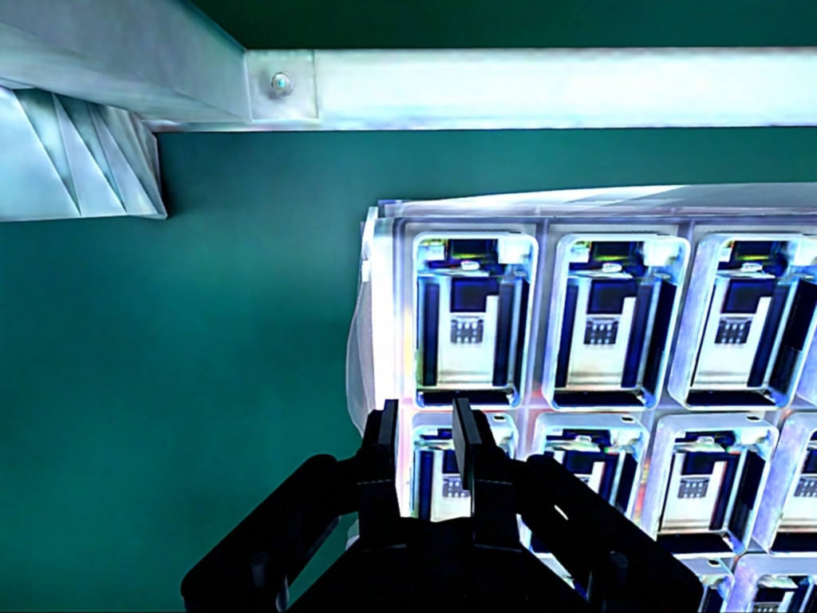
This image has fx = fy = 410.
Relative to the jaws, the side-to-side position of pixel (511,413) is 6.1 cm to the right.
In the wrist camera image, pointing straight at pixel (736,607) requires the gripper to move down.
The lateral offset of pixel (148,356) from the gripper fingertips is 19.2 cm to the left.
